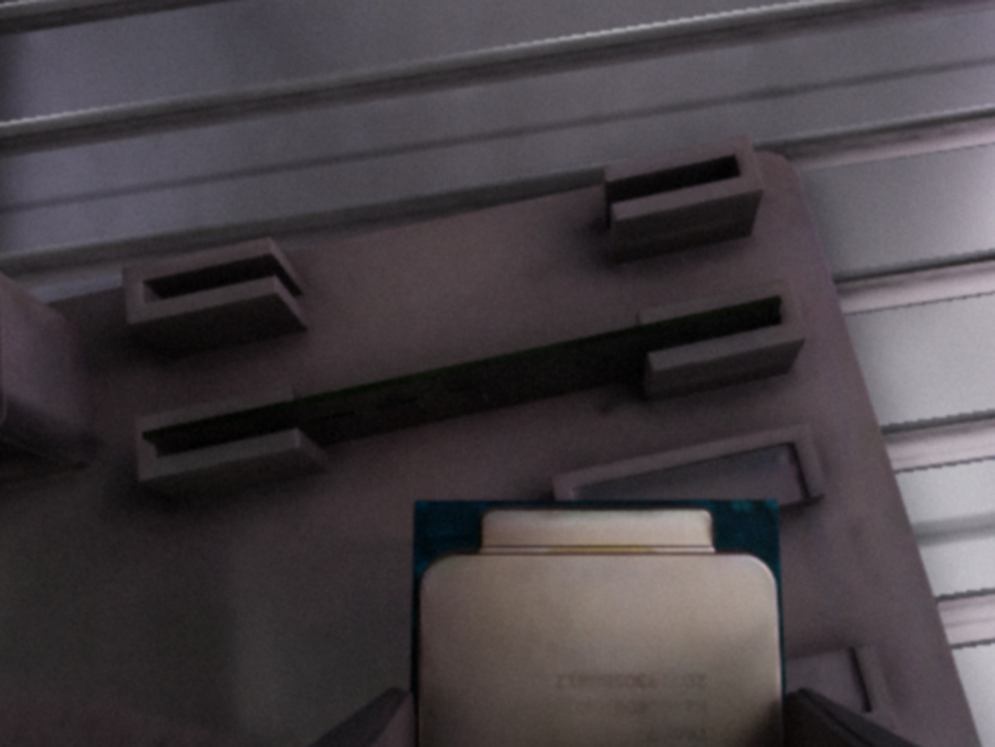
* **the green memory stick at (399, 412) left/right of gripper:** left
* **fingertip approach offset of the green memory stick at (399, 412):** 10.0 centimeters
